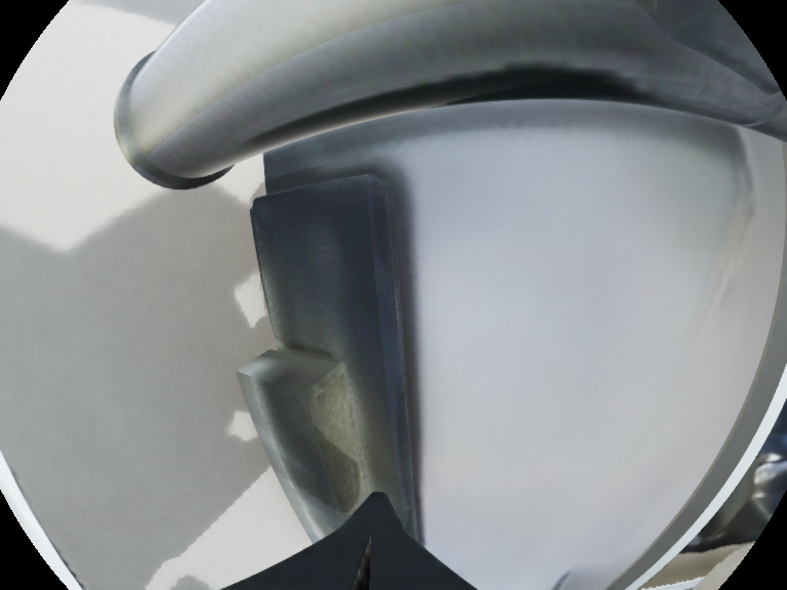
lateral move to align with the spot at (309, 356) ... 0.02 metres to the left
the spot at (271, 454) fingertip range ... 0.04 metres
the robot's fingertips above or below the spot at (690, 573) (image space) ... above
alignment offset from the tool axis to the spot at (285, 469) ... 0.03 metres to the left, 0.01 metres up
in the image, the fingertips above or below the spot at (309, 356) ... below
